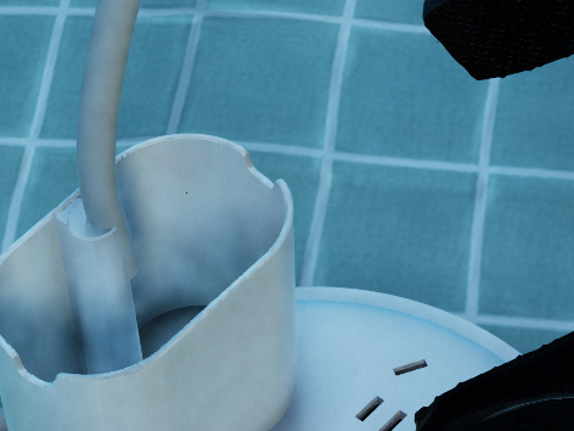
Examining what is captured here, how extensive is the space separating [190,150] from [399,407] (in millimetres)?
74

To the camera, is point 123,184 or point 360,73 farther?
point 360,73

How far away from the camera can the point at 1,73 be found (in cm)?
75.4

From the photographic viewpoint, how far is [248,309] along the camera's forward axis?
597mm

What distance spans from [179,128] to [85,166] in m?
0.149

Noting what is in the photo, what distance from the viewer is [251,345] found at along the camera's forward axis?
1.989ft

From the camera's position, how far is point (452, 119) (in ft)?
2.407

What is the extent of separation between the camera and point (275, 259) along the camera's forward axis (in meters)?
0.595

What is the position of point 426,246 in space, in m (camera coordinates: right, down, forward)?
(0.033, 0.007, 0.707)

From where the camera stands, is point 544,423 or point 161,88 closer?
point 544,423

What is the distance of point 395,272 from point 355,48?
2.96 inches

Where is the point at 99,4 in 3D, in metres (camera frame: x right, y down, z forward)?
(-0.037, -0.041, 0.571)

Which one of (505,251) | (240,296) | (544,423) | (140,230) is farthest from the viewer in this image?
(505,251)

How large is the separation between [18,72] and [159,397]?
0.188m

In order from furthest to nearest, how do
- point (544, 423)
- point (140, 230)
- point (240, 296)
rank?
point (140, 230)
point (240, 296)
point (544, 423)

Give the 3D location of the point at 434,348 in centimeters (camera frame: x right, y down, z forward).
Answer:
(3.3, 2.9, 64.7)

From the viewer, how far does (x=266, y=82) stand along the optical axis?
74.4 centimetres

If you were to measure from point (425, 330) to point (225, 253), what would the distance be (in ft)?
0.159

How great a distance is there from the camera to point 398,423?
64.0 cm

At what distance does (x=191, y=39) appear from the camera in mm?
754

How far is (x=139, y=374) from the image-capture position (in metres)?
0.577

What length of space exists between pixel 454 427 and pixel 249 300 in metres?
0.082

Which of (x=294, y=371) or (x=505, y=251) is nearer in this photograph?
(x=294, y=371)
